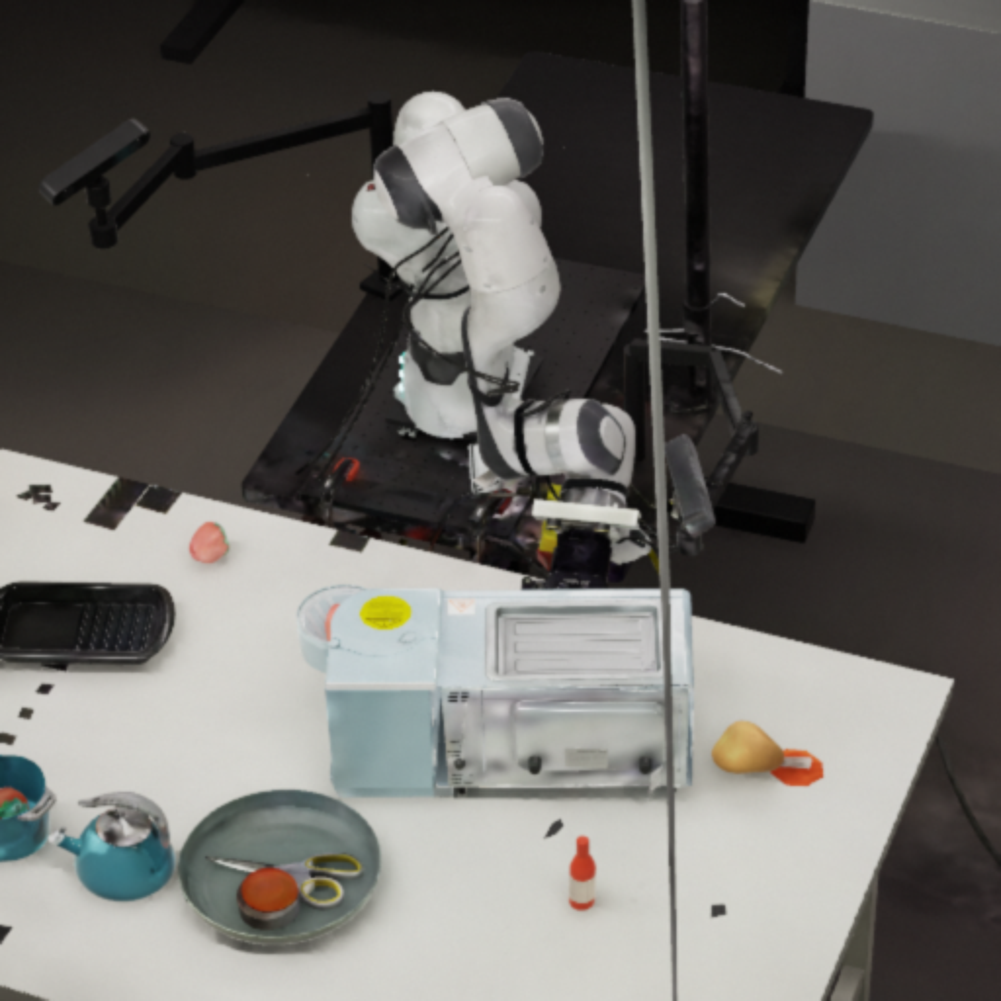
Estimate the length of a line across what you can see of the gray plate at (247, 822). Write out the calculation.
Physical size ≈ 24.9 cm
Edges: (178, 867), (381, 867)
Apparent size = 381 - 178 = 203 px
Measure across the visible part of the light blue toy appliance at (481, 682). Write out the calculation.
Physical size ≈ 24.8 cm
Edges: (481, 590), (481, 787)
Apparent size = 787 - 590 = 197 px
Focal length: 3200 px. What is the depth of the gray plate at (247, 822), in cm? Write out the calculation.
Distance from the camera = focal length * physical size / apparent size = 3200 * 24.9 / 203 = 392.5 cm
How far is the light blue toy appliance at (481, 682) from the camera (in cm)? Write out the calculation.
Distance from the camera = focal length * physical size / apparent size = 3200 * 24.8 / 197 = 402.8 cm
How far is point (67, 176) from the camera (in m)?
4.320
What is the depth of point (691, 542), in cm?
409.6
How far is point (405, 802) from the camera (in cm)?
404.1
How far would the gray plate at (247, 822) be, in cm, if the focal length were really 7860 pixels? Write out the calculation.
Distance from the camera = focal length * physical size / apparent size = 7860 * 24.9 / 203 = 964.1 cm
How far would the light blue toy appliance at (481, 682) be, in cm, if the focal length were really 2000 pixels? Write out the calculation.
Distance from the camera = focal length * physical size / apparent size = 2000 * 24.8 / 197 = 251.8 cm
